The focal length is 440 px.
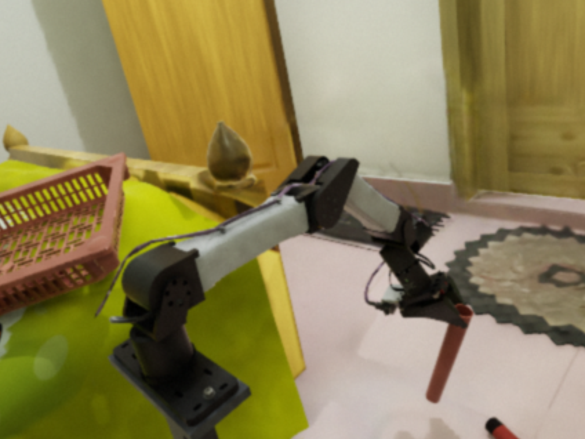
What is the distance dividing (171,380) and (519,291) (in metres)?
1.208

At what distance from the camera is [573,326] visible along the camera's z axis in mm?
1217

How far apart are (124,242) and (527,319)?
109.6 cm

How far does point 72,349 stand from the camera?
691 mm

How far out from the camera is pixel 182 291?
1.643 feet

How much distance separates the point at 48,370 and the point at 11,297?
0.148 metres

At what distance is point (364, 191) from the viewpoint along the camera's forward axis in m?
0.751

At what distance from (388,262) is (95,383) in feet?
1.848

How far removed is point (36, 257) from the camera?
2.808 feet

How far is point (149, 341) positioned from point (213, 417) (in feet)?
0.354

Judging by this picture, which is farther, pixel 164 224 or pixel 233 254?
pixel 164 224

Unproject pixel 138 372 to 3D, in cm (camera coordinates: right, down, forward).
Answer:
(-18.8, 18.5, 54.9)

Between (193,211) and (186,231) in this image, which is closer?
(186,231)

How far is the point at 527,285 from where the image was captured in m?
1.413

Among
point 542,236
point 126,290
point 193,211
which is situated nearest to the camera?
point 126,290

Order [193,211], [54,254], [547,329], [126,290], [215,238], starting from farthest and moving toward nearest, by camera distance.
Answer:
[547,329] → [193,211] → [54,254] → [215,238] → [126,290]

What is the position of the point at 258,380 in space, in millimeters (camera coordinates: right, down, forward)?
(-74, 348, 982)

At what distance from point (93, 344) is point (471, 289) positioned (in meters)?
1.157

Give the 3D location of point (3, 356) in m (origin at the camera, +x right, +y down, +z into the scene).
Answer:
(-0.435, 0.205, 0.671)

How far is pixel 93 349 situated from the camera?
2.315 feet

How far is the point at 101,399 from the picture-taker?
726 mm

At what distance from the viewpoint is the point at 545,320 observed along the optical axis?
49.41 inches

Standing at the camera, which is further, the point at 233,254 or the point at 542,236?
the point at 542,236
